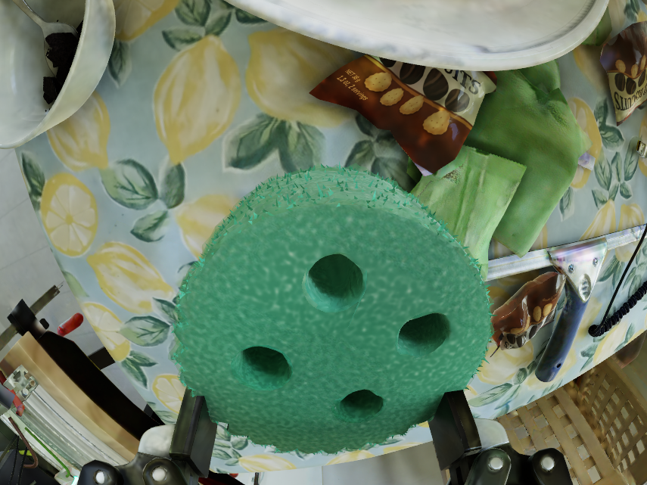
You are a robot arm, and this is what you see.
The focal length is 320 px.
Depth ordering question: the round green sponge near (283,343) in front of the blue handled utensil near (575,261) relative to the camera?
yep

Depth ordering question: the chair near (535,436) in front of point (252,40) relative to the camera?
nope

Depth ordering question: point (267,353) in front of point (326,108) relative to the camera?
yep

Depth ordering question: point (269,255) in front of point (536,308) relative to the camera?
yep

